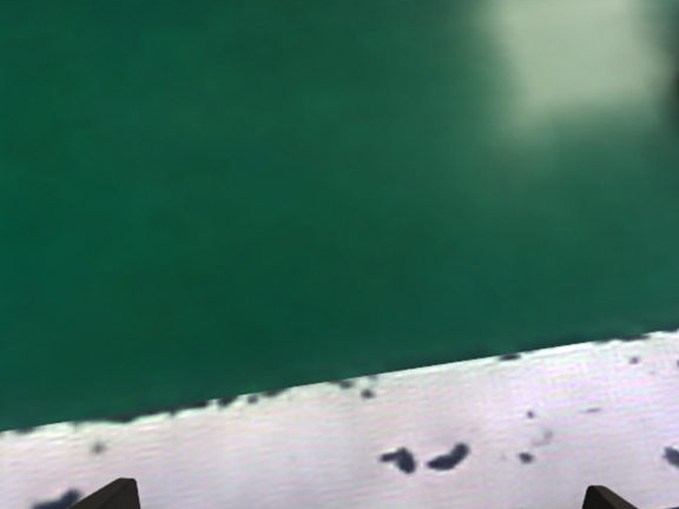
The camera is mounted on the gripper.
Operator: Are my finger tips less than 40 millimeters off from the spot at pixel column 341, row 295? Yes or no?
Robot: no
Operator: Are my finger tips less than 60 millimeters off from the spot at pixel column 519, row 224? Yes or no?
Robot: no
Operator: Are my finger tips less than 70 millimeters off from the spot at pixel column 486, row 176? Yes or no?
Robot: no
